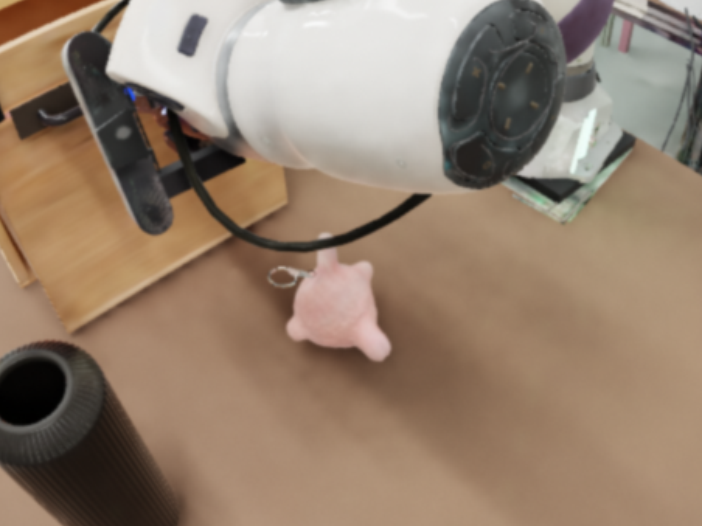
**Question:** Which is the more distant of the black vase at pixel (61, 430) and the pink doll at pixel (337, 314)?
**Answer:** pink doll

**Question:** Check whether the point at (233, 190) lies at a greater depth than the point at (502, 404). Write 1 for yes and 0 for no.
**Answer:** 1

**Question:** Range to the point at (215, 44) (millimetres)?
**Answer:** 280

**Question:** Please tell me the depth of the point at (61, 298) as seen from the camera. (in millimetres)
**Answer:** 578

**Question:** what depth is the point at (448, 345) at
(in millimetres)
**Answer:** 600

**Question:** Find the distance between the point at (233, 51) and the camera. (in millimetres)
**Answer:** 270

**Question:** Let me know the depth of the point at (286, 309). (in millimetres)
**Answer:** 636

